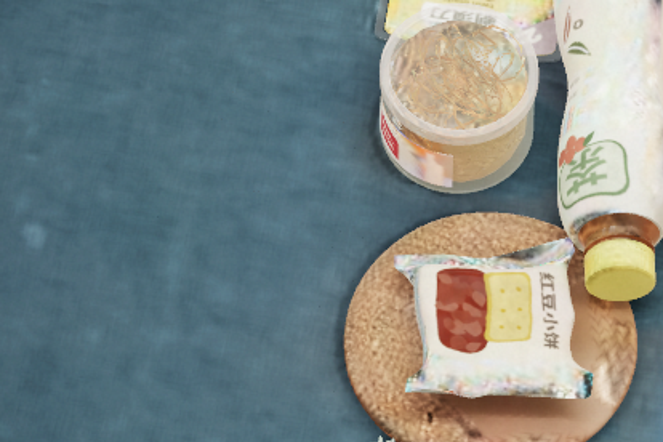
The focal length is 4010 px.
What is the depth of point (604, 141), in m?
2.16
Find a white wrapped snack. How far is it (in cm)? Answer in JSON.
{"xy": [519, 330], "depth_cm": 213.3}
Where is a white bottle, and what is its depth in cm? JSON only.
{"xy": [601, 63], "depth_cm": 218.6}
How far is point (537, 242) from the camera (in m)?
2.19
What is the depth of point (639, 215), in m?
2.15
